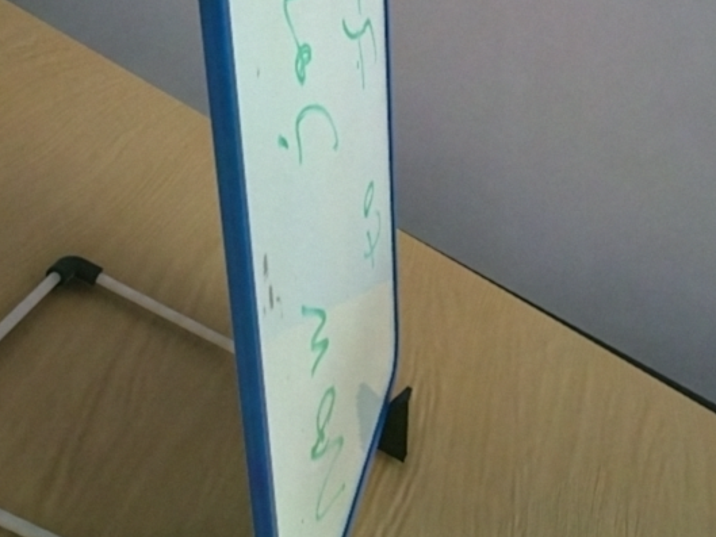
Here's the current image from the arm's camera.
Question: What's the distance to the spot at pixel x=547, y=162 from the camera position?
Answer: About 0.693 m.

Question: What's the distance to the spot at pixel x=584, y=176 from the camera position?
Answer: About 0.692 m.

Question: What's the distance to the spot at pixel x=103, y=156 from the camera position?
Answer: About 0.554 m.

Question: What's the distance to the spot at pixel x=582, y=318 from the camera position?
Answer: About 0.733 m.

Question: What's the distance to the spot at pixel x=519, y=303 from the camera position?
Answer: About 0.651 m.

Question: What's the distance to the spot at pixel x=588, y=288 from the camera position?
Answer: About 0.723 m.

